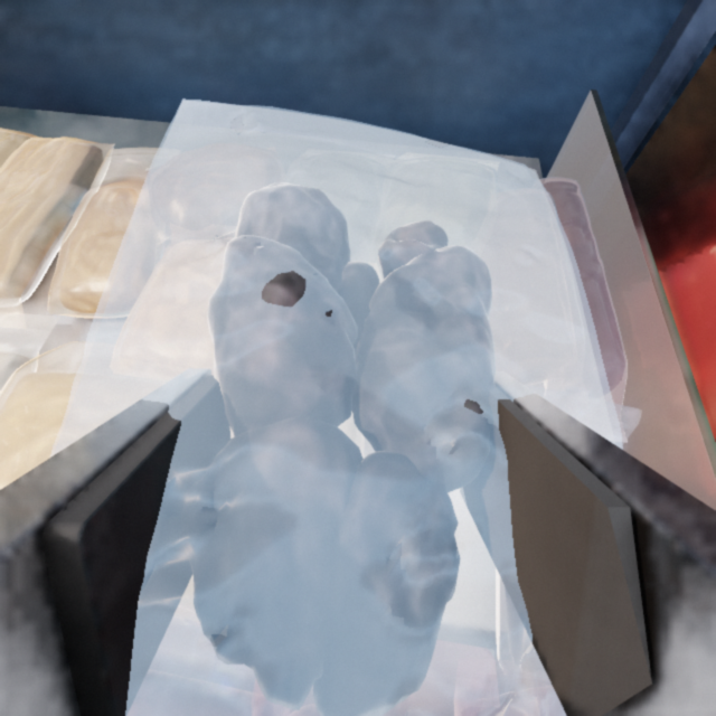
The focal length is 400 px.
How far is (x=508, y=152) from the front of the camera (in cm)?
42.7

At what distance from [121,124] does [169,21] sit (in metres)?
0.13

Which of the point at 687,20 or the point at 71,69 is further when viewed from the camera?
the point at 71,69

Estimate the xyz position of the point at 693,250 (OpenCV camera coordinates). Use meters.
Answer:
(0.247, -0.079, 0.292)

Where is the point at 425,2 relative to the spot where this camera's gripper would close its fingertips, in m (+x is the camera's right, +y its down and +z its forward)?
(0.058, -0.306, 0.252)

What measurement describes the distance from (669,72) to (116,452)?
0.47 metres

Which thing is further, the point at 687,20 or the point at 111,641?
the point at 687,20

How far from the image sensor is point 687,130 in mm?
313

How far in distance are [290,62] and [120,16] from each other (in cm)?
15.5

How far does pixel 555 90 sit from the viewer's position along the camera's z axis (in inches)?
14.58

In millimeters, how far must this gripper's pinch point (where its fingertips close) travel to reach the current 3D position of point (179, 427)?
32

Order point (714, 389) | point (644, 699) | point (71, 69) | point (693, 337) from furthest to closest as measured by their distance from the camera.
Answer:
point (71, 69), point (693, 337), point (714, 389), point (644, 699)

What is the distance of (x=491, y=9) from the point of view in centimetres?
32.5

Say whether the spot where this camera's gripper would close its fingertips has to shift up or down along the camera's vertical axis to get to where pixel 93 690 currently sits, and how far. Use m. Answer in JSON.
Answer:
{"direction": "down", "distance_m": 0.016}

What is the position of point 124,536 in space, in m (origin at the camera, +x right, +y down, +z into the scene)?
(-0.022, 0.017, 0.038)

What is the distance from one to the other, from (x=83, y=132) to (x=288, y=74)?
0.23 meters

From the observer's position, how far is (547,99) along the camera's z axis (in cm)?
37.8

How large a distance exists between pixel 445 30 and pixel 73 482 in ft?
1.43

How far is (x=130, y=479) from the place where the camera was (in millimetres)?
39

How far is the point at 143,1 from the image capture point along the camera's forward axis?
34.7 cm

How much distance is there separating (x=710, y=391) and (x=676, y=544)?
31.1cm

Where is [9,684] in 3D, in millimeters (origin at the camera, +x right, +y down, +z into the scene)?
(-25, 23, 28)

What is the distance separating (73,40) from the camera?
1.247 ft

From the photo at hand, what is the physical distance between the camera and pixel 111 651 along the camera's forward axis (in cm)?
3.6

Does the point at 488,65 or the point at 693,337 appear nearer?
the point at 693,337

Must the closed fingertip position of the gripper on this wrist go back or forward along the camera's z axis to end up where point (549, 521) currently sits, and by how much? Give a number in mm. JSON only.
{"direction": "back", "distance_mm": 31}

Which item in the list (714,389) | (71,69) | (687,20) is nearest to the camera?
(714,389)
